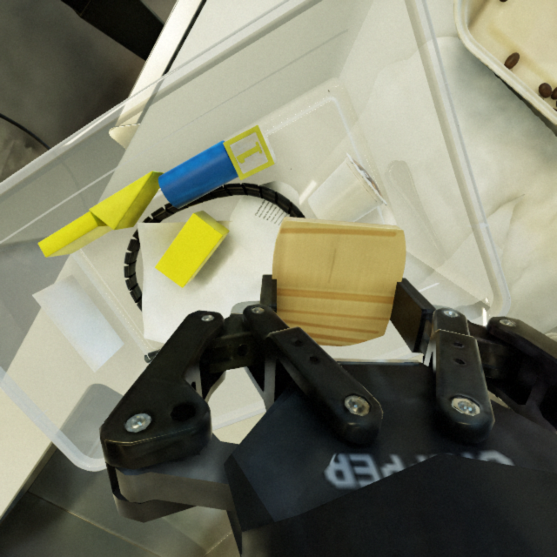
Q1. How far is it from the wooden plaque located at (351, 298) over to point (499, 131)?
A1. Looks like 0.206 metres.

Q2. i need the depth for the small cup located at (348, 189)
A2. Looks like 0.227 metres.

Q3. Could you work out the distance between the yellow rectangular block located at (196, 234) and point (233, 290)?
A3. They're about 0.066 metres apart.

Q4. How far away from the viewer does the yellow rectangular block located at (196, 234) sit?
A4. Around 0.260 metres.

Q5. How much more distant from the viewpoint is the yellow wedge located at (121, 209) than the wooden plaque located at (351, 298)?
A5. 0.094 metres, approximately.

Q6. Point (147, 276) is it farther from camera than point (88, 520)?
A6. No

